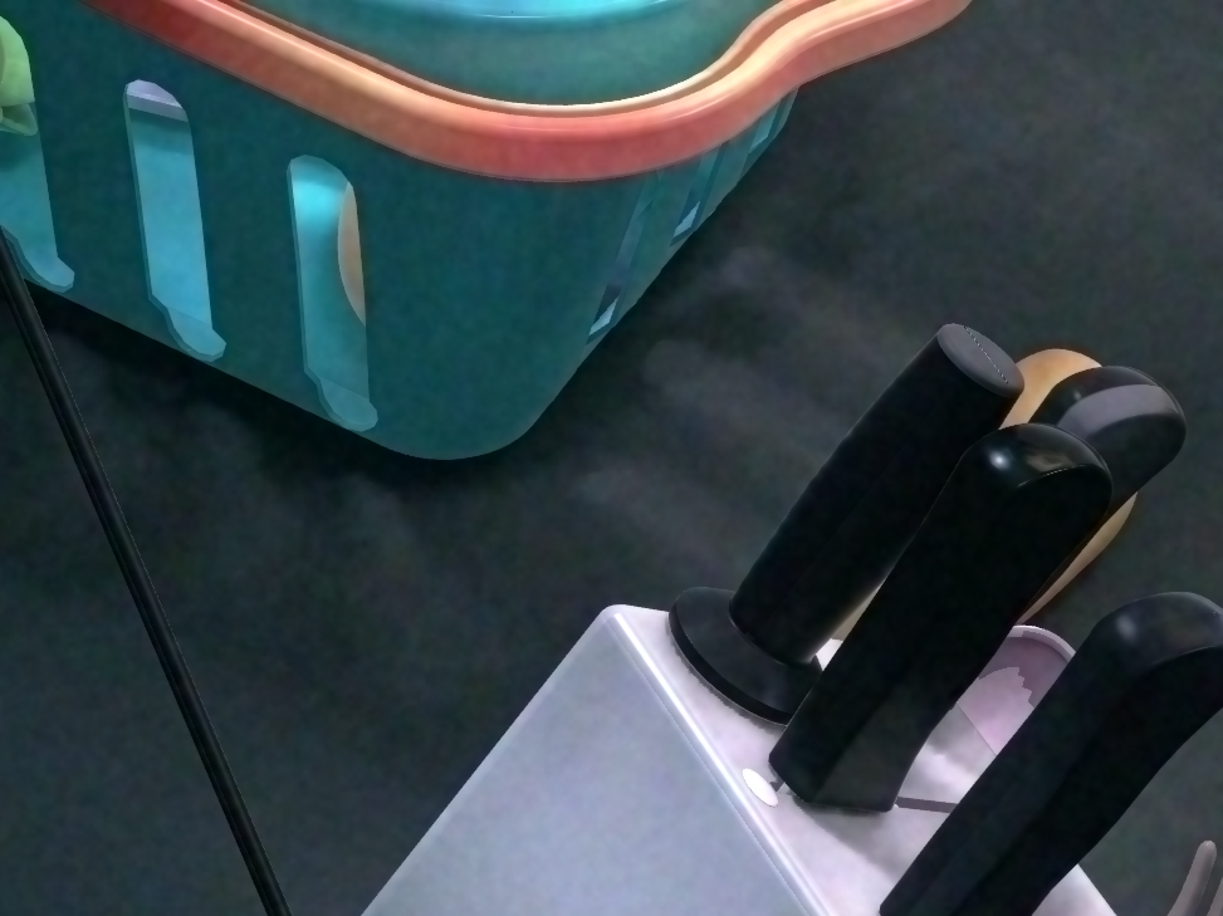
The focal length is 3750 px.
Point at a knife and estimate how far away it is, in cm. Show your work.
Location: (942, 576)
Edges: (807, 804), (1071, 432)
Size in the image = √((1071 - 807)² + (804 - 432)²) = 456 px
True size ≈ 5.7 cm
Distance = focal length · true size / size in the image = 3750 · 5.7 / 456 = 46.9 cm
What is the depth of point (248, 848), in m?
0.26
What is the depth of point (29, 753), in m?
0.62
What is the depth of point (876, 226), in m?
0.74
